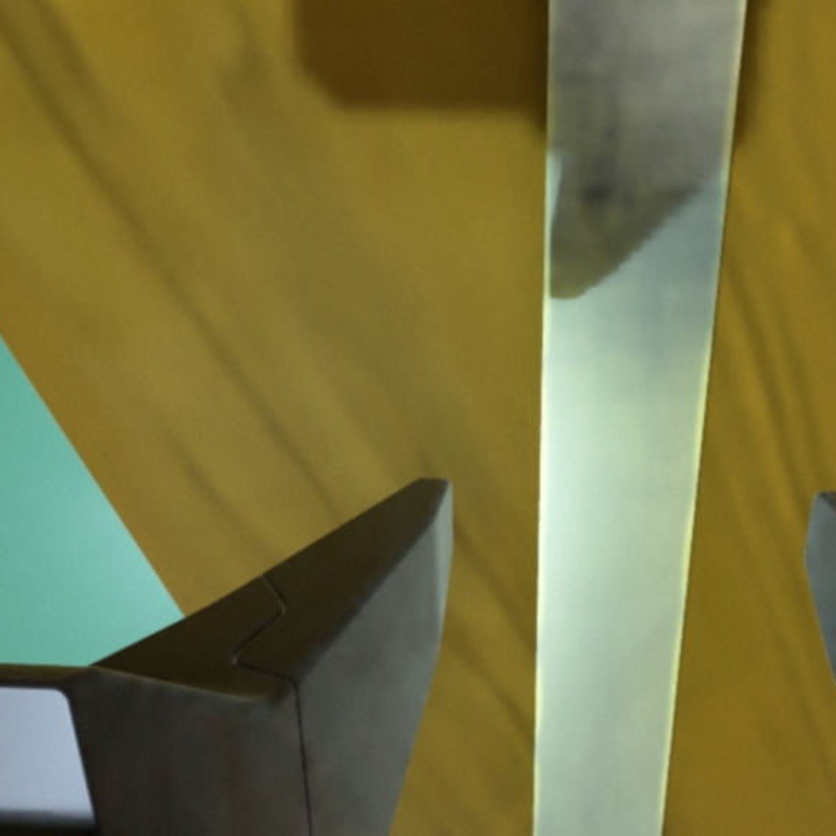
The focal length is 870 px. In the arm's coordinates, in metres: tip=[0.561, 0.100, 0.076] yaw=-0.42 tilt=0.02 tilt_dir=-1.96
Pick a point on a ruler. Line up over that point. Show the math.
Ruler: pixel (598, 380)
Going straight down, the gripper lands at: (612, 414)
Gap right in the picture ≈ -0.002 m
Gap up in the picture ≈ 0.005 m
Picture right, in the arm's axes = (cos(yaw), sin(yaw)) = (cos(-0.42), sin(-0.42)) = (0.913, -0.408)
Picture up, in the arm's axes = (-sin(yaw), cos(yaw)) = (0.408, 0.913)
Move = gap right × picture right + gap up × picture up = -0.002 × (0.913, -0.408) + 0.005 × (0.408, 0.913) = (0.000, 0.005) m
Goal = tip + move = (0.561, 0.100) + (0.000, 0.005) = (0.561, 0.105) m
Distance to move = √(0.000² + 0.005²) = 0.005 m
Already lined up (within 0.02 m)? 0.005 < 0.02, so yes
